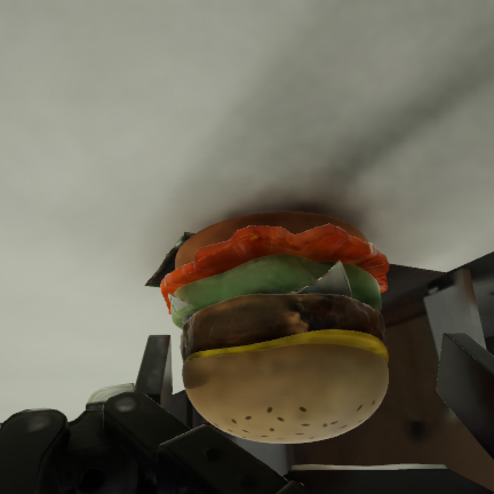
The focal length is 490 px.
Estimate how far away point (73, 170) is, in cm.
13.1
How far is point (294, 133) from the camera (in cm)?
11.9
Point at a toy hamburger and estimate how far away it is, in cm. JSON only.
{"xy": [270, 381], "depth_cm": 12.9}
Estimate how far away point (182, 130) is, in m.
0.117
